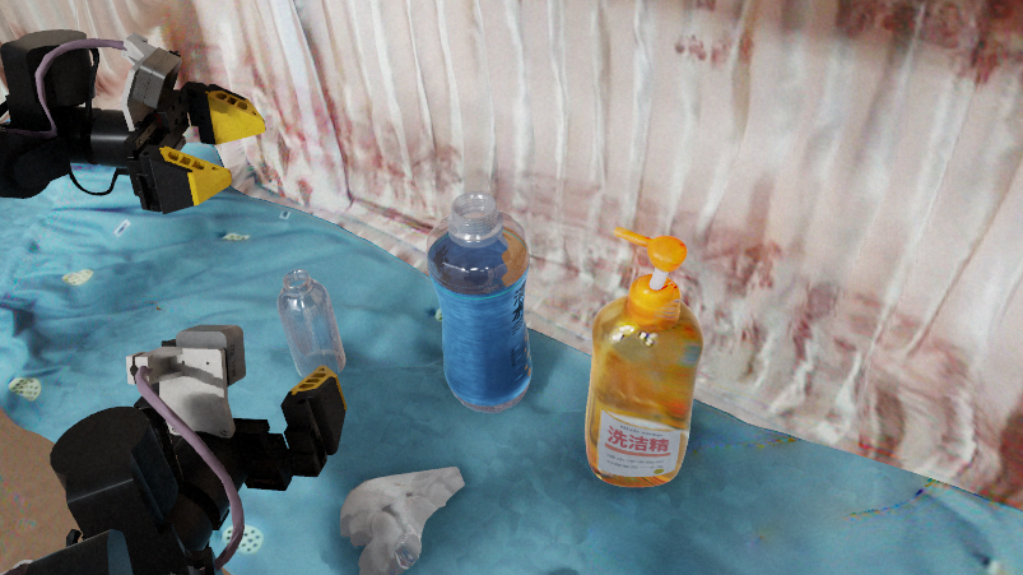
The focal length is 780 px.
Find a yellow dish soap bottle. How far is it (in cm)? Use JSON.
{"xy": [642, 408], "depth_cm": 60.8}
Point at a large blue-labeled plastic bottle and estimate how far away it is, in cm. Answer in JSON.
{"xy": [494, 339], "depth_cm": 69.2}
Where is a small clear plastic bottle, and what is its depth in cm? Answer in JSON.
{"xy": [300, 323], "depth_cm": 74.9}
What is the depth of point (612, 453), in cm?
65.4
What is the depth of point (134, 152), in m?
0.728
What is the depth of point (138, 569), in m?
0.466
